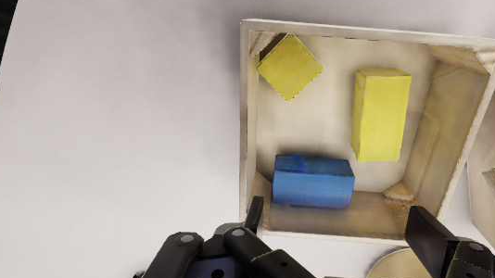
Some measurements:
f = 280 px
Would a 3 in slot accommodate the blue block at (338,176) widthwise? Format: JSON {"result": true}
Teleop here, how wide is the small yellow block at (301,64) so I can set the jaws (inches)? Format: JSON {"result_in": 1.2}
What's the real length of the yellow block at (372,108), longest dimension (inches)? Format: JSON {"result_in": 2.5}
I want to know how far the yellow block at (372,108) is from the blue block at (338,176). I need it in inches. Format: JSON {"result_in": 2.1}
Tell me if the yellow block at (372,108) is wider than 0.91 in. Format: JSON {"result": true}
Length of the blue block at (338,176) (longest side) (inches)? Format: JSON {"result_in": 2.3}
